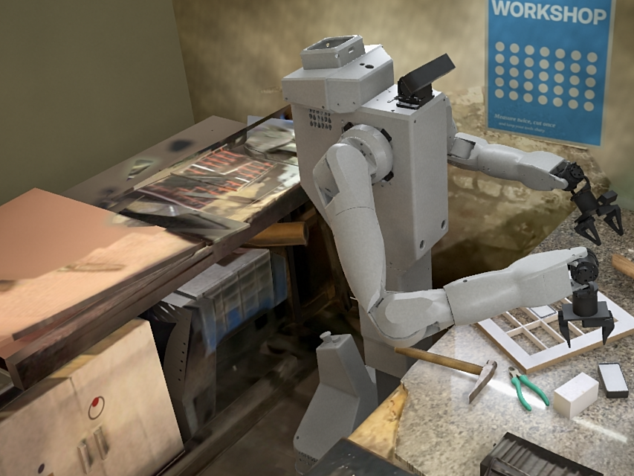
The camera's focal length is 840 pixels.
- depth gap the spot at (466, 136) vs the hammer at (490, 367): 0.67 meters.
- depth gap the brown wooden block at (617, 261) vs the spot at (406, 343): 0.52 meters.
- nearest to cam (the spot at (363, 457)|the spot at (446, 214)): The spot at (363, 457).
